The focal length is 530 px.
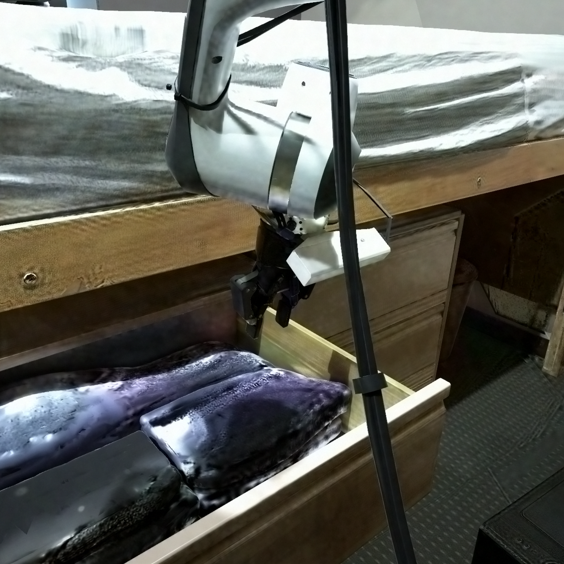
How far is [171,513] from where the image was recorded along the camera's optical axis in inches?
27.20

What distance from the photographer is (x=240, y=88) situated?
79.9 centimetres

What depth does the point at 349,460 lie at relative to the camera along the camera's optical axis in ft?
2.086

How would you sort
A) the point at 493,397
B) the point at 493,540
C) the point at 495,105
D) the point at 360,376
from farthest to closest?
the point at 493,397, the point at 495,105, the point at 493,540, the point at 360,376

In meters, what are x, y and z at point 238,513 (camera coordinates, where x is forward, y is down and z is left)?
(0.520, 0.227, 0.043)

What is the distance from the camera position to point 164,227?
788 millimetres

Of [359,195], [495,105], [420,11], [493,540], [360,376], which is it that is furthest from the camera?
[420,11]

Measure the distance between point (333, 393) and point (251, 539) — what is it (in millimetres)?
336

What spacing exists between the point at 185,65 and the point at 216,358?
623 mm

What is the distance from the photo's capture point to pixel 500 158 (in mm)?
1306

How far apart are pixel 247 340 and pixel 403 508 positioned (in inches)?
35.55

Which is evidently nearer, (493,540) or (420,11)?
(493,540)

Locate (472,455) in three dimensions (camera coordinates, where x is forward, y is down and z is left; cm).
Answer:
(165.6, 54.3, -59.4)

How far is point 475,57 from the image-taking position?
1.150 metres

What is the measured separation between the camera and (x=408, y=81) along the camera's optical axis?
3.290 ft

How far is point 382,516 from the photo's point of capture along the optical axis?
0.731m

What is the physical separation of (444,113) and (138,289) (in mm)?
715

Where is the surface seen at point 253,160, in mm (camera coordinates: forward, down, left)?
(476, -109, 26)

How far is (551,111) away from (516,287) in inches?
35.28

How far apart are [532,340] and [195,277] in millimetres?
1721

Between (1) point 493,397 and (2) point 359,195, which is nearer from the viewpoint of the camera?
(2) point 359,195

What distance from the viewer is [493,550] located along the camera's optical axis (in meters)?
0.841
